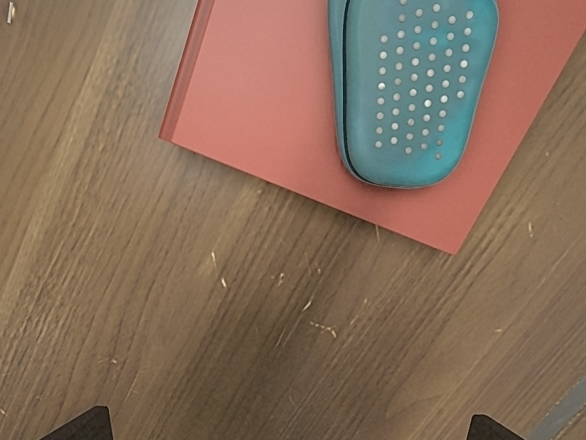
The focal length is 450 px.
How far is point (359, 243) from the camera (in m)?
0.27
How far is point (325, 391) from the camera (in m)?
0.30
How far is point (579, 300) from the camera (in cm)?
27.7
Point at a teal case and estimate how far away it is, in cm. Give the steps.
Pixel: (437, 52)
Endpoints: (331, 72), (486, 72)
Span in pixels = 486 − 331 = 155 px
Physical span ≈ 6.1 cm
Depth = focal length × physical span ÷ span in pixels = 450 × 6.1 ÷ 155 = 17.7 cm
